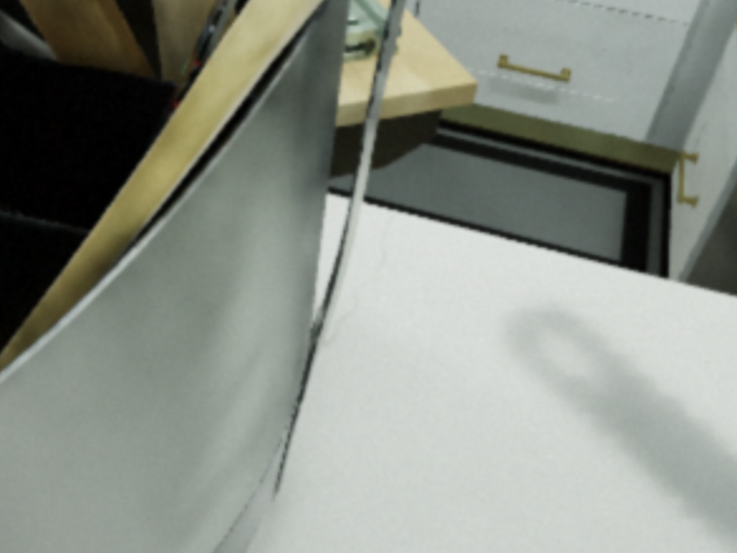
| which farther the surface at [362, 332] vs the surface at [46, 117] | The surface at [362, 332] |
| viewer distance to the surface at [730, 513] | 270 mm |
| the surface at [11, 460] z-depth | 112 mm |
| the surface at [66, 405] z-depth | 114 mm |
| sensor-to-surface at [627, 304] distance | 331 mm |
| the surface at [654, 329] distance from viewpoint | 323 mm |
